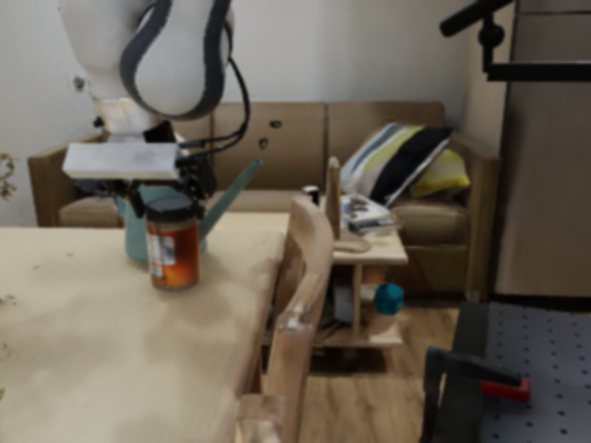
The light blue watering can located at 223,205 has a depth from the camera of 85.0 cm.
The jar located at 182,246 has a depth from the camera of 79.1 cm.
The dining chair located at 316,268 has a depth from the camera of 60.8 cm.
The spot at pixel 514,166 has a depth from the camera of 217.9 cm.
